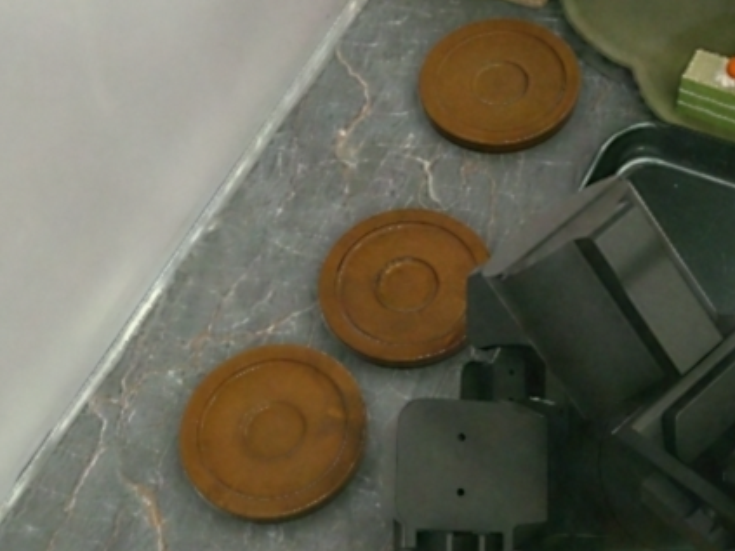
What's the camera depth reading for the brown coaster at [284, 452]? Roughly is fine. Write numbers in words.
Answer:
Sixty-nine centimetres
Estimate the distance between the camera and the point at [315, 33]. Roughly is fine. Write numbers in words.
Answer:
Eighty-nine centimetres
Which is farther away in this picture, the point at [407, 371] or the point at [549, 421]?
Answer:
The point at [407, 371]
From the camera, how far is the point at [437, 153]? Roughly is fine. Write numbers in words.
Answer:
Eighty centimetres
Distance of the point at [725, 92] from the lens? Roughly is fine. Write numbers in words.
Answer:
Seventy-five centimetres
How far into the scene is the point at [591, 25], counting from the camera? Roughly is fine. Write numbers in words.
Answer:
Eighty-three centimetres
